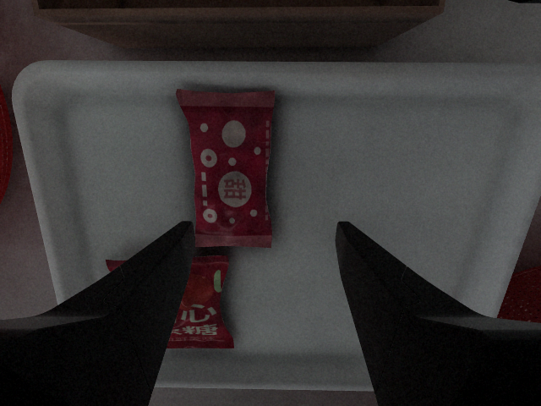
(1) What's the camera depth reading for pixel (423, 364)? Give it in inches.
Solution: about 2.5 inches
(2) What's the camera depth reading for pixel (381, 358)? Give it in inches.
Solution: about 3.3 inches
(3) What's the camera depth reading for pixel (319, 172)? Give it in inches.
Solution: about 7.6 inches
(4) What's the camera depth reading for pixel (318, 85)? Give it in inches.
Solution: about 6.7 inches
